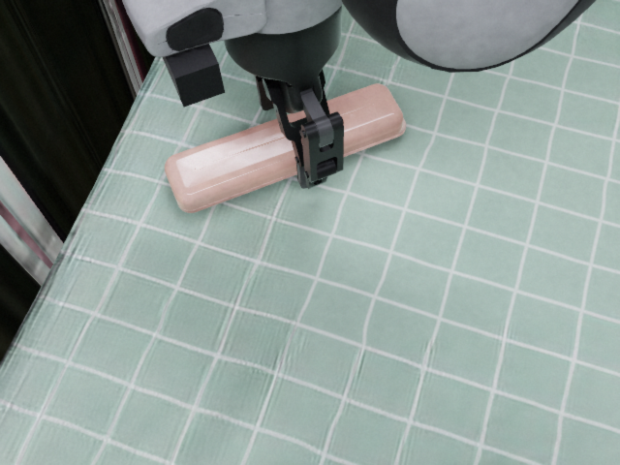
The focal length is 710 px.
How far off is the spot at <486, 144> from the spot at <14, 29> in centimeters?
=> 38.9 cm
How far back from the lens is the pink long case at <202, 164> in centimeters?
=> 54.0 cm
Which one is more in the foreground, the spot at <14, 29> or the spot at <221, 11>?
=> The spot at <221, 11>
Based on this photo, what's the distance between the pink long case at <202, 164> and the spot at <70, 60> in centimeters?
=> 50.5 cm
